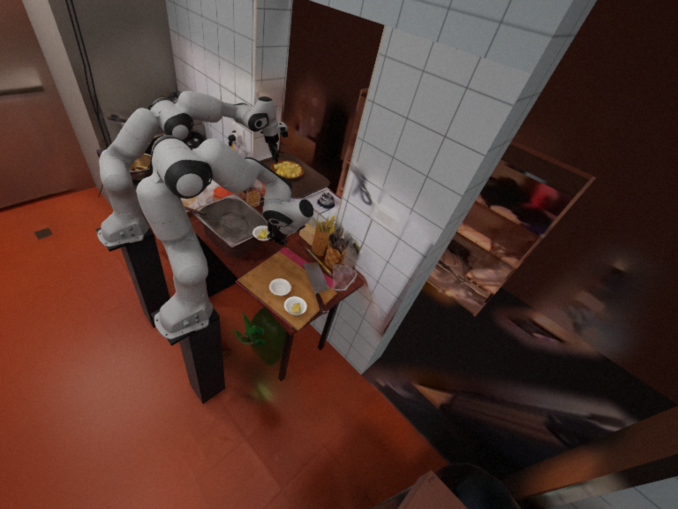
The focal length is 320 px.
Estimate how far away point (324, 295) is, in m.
1.46
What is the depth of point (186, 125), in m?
1.30
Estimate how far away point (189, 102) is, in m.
1.30
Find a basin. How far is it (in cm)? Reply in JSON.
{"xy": [245, 215], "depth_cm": 169.1}
